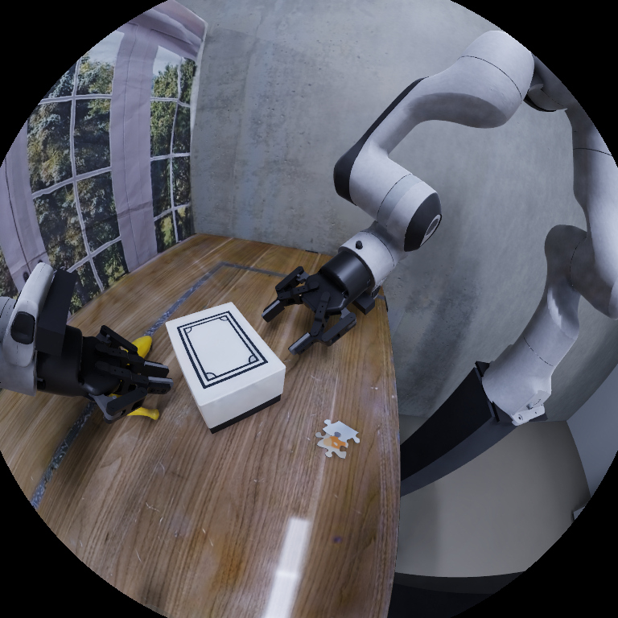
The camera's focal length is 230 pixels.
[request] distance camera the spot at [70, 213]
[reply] 29.6 centimeters
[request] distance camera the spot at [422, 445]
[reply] 55.2 centimeters
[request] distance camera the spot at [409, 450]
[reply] 61.8 centimeters
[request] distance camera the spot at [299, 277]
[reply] 38.7 centimeters
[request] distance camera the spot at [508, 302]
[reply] 75.7 centimeters
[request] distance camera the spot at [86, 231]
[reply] 36.2 centimeters
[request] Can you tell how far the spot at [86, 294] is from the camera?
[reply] 40.6 centimeters
